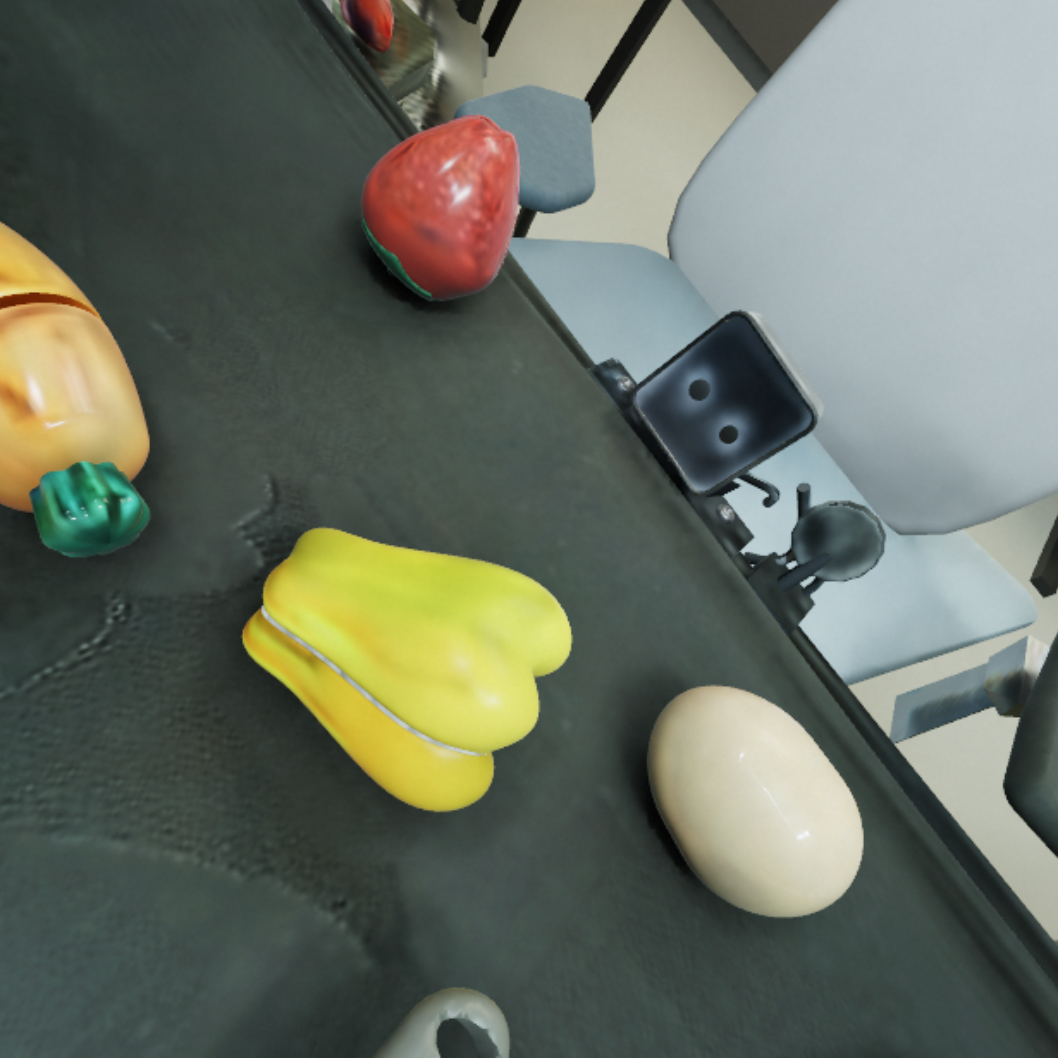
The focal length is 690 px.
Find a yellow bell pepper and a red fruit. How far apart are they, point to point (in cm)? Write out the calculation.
Yellow bell pepper: at (477, 671), depth ~ 11.9 cm
Red fruit: at (463, 210), depth ~ 19.1 cm
Difference in the image plane ~ 12.0 cm
Depth difference = 19.1 - 11.9 = 7.2 cm
Straight-line distance = sqrt(difference in the image plane**2 + depth difference**2) = sqrt(12.0**2 + 7.2**2) = 14.0 cm
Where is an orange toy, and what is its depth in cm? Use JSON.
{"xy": [57, 384], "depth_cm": 12.2}
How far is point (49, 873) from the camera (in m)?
0.122
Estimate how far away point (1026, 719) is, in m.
0.413
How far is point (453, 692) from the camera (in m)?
0.119
